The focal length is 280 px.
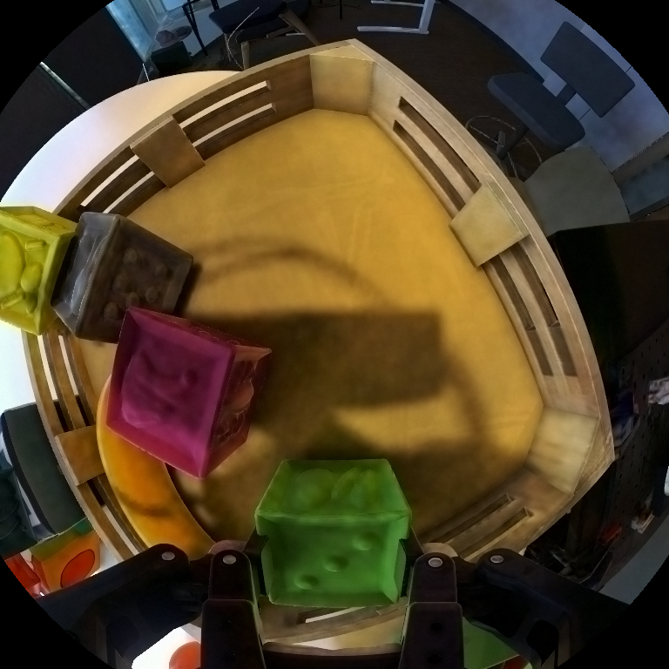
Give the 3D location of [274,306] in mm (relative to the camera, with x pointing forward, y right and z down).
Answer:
(142, -31, -15)

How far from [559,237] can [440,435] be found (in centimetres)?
21.2

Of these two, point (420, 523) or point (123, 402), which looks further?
point (420, 523)

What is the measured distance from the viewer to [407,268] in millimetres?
143

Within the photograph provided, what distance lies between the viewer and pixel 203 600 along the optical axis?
0.157 feet

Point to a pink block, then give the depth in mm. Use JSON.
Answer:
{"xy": [172, 416], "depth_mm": 89}

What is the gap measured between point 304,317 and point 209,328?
0.05 metres

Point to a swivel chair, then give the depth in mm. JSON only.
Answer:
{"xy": [535, 99], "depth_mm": 638}

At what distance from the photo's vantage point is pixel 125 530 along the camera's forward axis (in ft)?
0.34

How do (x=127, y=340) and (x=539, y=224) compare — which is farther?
(x=539, y=224)

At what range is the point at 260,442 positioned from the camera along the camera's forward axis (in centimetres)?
13.8

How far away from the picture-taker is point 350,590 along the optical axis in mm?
77

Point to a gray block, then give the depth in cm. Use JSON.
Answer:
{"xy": [110, 268], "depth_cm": 8.7}

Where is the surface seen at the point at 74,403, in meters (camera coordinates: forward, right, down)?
(0.117, -0.166, 0.044)

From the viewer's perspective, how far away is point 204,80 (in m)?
0.16

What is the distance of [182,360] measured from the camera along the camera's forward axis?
90 millimetres

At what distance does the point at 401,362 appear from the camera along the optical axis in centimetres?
14.0

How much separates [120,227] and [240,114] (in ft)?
0.35

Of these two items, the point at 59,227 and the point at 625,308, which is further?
the point at 625,308

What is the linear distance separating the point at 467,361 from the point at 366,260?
0.08 meters

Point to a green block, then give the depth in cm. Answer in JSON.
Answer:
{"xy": [352, 525], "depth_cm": 8.0}
